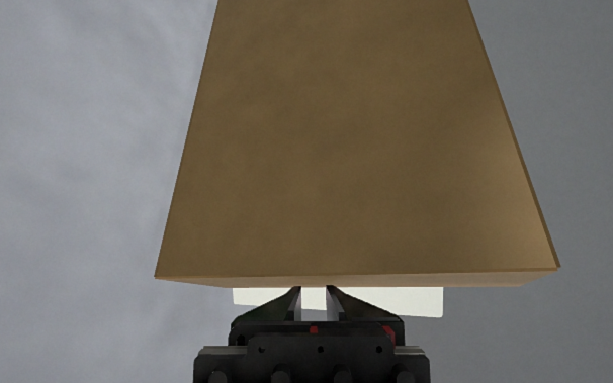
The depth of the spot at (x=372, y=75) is 196 mm.
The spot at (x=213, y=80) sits 275 mm from the camera.
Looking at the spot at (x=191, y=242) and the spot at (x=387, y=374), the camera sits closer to the spot at (x=387, y=374).
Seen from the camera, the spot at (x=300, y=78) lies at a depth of 225 mm.
